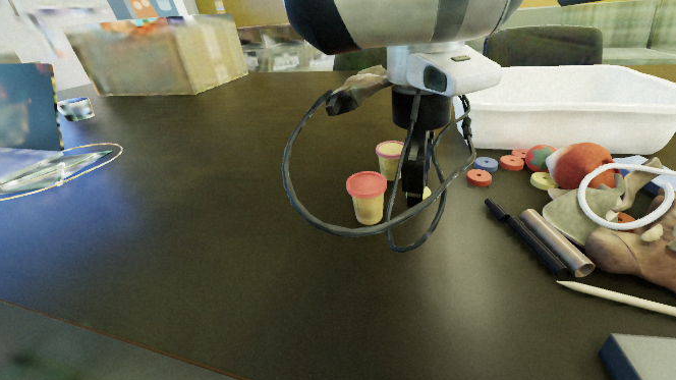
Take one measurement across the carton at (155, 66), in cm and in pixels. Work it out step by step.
Real span ≈ 30.9 cm
Edge pixels: (152, 17), (157, 94)
Span in the image = √((157 − 152)² + (94 − 17)²) = 77 px
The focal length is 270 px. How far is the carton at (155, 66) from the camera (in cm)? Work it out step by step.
Distance from the camera = focal length × real span ÷ span in the image = 270 × 30.9 ÷ 77 = 108.4 cm
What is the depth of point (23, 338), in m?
1.012
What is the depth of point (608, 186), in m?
0.345
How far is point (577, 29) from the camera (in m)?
1.042
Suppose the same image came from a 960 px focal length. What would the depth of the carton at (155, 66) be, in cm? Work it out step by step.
Distance from the camera = focal length × real span ÷ span in the image = 960 × 30.9 ÷ 77 = 385.2 cm
